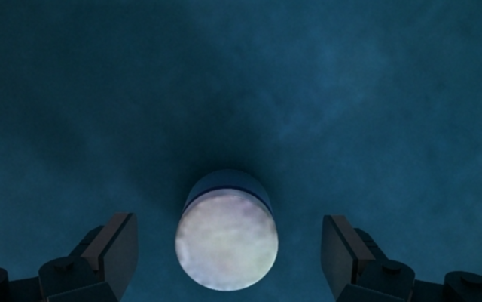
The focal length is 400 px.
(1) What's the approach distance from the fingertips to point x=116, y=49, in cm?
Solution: 3.3 centimetres more.
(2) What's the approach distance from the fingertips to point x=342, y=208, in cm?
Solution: 3.4 centimetres more.
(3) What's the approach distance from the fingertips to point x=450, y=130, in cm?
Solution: 3.4 centimetres more.
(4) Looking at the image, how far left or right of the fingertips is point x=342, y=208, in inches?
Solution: That's 2.0 inches right.
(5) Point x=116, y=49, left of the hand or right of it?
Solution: That's left.
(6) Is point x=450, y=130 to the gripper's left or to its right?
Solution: From what I can see, right.
